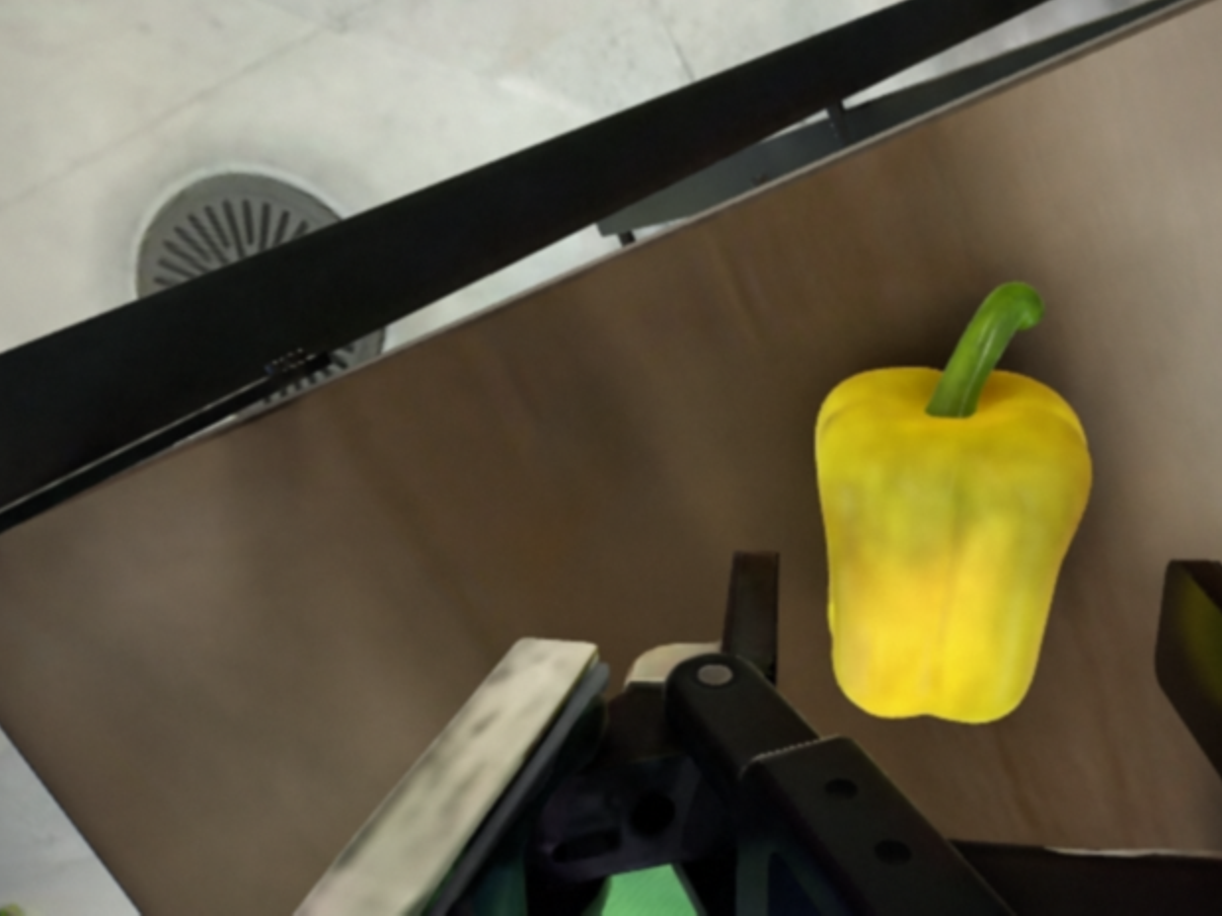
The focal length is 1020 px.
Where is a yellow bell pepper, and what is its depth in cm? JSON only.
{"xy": [928, 476], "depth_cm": 15.5}
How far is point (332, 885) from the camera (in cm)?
8.2
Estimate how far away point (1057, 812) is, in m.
0.222
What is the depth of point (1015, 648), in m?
0.168
